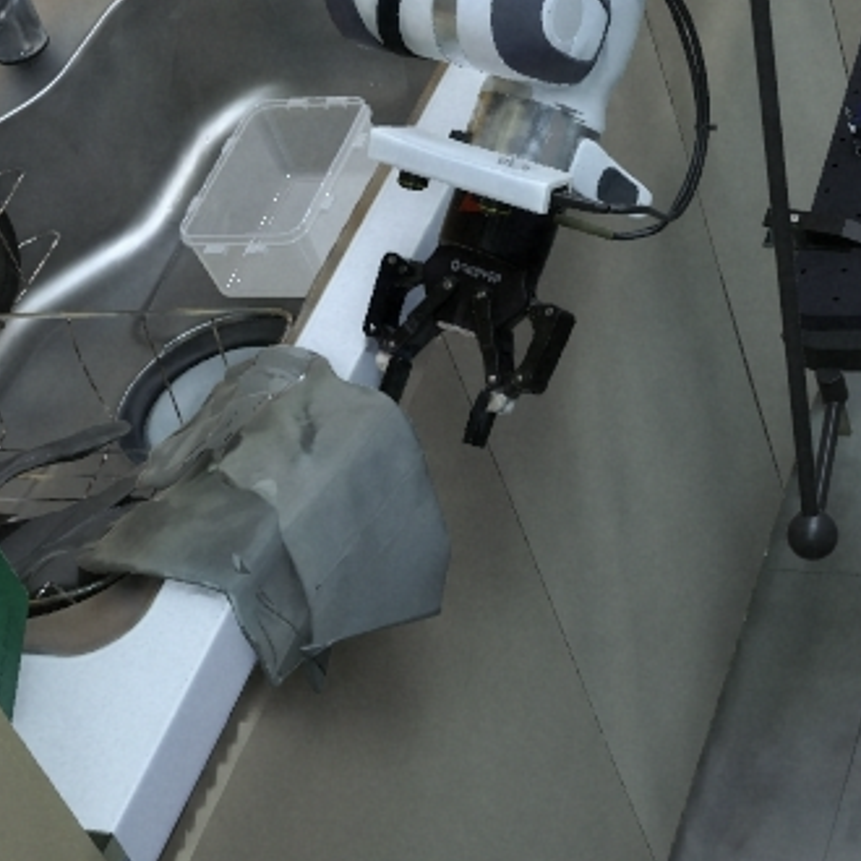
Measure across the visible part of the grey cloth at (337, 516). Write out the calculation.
Physical size ~ 22.3 cm
Edges: (211, 390), (436, 615)
Size in the image = sqrt((436 - 211)**2 + (615 - 390)**2) = 318 px
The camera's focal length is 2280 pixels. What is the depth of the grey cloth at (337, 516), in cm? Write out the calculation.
Depth = focal length * physical size / size in the image = 2280 * 22.3 / 318 = 159.9 cm
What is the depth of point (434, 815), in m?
1.666
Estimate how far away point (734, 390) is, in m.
2.283
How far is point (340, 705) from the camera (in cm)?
153.2
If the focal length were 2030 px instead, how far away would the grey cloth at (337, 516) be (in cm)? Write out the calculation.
Depth = focal length * physical size / size in the image = 2030 * 22.3 / 318 = 142.4 cm
